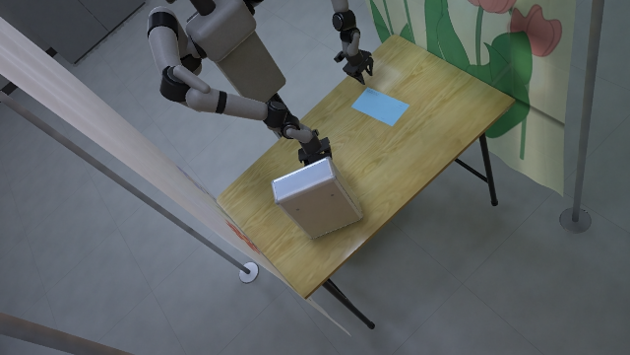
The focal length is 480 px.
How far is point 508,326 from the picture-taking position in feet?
6.30

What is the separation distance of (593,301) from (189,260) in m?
1.99

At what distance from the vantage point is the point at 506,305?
1965 mm

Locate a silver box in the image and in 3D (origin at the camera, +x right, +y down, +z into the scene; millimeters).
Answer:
(307,207), at (-22, 90, 1439)

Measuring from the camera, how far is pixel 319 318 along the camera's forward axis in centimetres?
224.8

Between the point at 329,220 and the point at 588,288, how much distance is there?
3.698 ft

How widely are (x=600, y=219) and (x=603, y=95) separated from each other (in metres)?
0.65

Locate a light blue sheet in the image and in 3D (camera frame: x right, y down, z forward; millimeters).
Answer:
[382,110], at (248, -244, 1763)

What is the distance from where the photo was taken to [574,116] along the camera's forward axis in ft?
7.44

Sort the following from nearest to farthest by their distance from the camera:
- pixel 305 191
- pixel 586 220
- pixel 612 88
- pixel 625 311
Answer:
1. pixel 305 191
2. pixel 625 311
3. pixel 586 220
4. pixel 612 88

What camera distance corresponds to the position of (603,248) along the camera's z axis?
6.336ft

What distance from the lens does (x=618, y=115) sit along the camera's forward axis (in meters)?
2.19

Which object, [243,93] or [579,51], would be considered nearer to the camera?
[243,93]

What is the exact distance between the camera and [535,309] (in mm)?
1915

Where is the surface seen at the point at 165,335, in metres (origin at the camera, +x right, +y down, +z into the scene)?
(-0.785, 0.832, 2.526)

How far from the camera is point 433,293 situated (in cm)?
210.2

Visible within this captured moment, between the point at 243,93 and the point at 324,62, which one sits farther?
the point at 324,62

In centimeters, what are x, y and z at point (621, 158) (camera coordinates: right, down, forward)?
(133.3, -8.3, 208.6)

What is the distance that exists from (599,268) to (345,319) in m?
1.07
